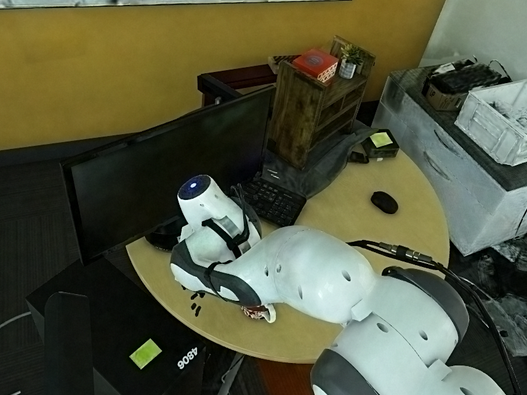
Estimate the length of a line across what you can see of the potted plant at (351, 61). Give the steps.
Real size ≈ 11.4 cm
Opposite edges: (350, 78), (353, 46)
Apparent size = √((353 - 350)² + (78 - 46)²) = 32 px
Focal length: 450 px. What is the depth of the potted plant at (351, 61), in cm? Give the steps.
Depth = focal length × real size / apparent size = 450 × 11.4 / 32 = 160.3 cm
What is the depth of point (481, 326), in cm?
205.8
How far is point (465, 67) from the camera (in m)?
2.36
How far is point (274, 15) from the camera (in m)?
2.35
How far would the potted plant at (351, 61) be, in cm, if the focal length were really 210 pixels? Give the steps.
Depth = focal length × real size / apparent size = 210 × 11.4 / 32 = 74.8 cm
